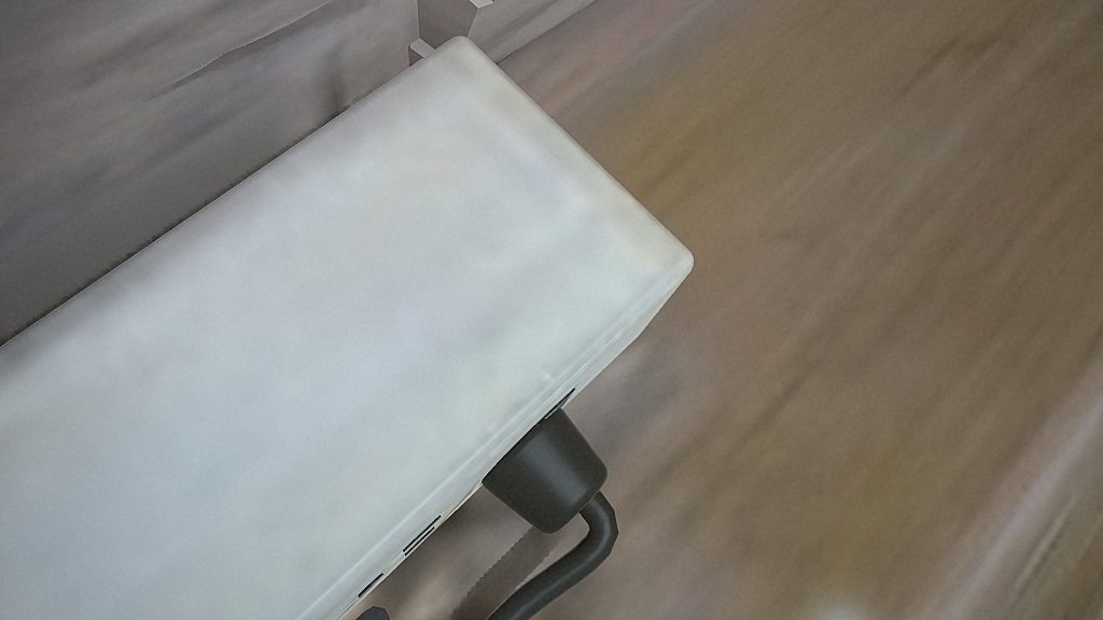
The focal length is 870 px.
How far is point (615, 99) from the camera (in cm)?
23.6
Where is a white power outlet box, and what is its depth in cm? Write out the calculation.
Pixel: (270, 412)
Edges: (28, 328), (645, 328)
Size in the image = 645 - 28 = 617 px
Physical size: about 10.6 cm
Depth = focal length * physical size / size in the image = 870 * 10.6 / 617 = 14.9 cm
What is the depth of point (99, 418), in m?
0.140
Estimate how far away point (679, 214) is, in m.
0.227
